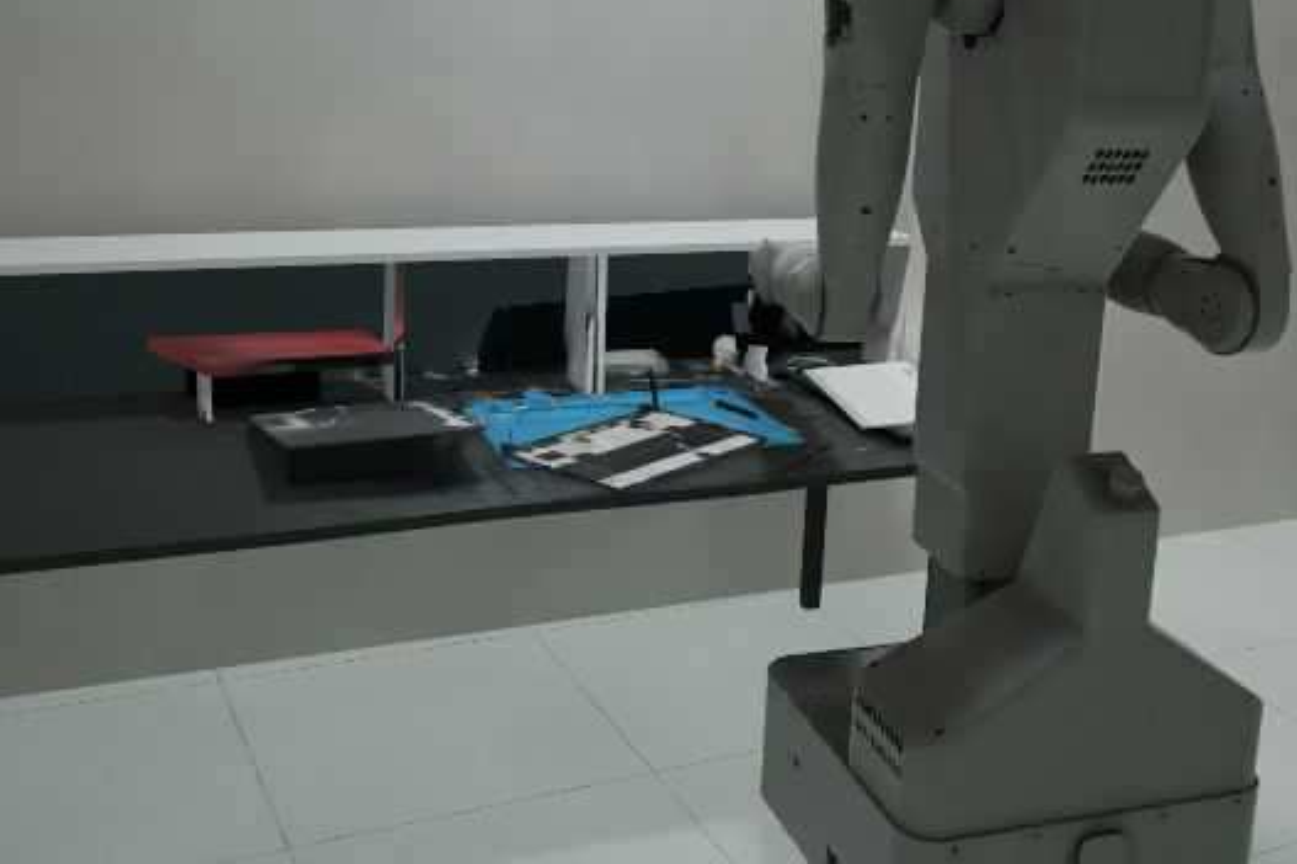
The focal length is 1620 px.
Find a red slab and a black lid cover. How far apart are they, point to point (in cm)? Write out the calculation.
Red slab: pixel (284, 355), depth ≈ 240.2 cm
Black lid cover: pixel (370, 424), depth ≈ 220.3 cm
Offset across the image ≈ 19.8 cm
Depth offset = 240.2 − 220.3 = 19.9 cm
Total distance = √(offset across the image² + depth offset²) = √(19.8² + 19.9²) = 28.1 cm
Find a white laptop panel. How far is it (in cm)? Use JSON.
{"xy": [889, 387], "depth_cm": 266.6}
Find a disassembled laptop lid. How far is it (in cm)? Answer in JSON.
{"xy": [623, 439], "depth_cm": 238.4}
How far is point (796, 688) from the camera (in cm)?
218.3
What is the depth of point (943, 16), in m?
1.925
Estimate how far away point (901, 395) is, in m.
2.626
